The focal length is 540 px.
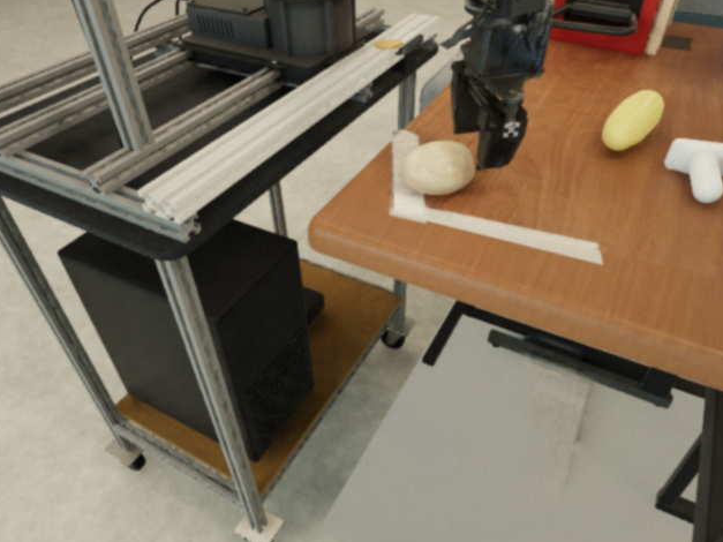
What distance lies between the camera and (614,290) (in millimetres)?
336

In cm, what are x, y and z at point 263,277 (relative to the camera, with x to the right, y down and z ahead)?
(-11.6, 0.8, 64.0)

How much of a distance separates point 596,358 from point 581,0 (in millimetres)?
737

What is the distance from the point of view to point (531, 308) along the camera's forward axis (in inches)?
13.29

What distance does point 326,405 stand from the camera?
34.44 inches

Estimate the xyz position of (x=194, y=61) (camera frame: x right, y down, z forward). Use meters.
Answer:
(-0.197, -0.247, 0.640)

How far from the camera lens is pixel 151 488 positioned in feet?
3.078

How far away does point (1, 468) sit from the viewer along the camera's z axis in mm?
972

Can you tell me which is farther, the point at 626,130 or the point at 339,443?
the point at 339,443

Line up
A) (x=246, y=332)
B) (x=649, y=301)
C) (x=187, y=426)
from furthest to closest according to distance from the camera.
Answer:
(x=187, y=426)
(x=246, y=332)
(x=649, y=301)

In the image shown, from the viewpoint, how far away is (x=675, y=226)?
383 millimetres

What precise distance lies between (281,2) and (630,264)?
42.5cm

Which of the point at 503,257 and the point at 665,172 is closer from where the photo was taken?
the point at 503,257

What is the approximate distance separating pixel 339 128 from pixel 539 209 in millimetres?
253

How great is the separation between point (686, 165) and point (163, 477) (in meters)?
0.916

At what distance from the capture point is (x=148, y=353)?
0.728m

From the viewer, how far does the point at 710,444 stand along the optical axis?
0.566 metres
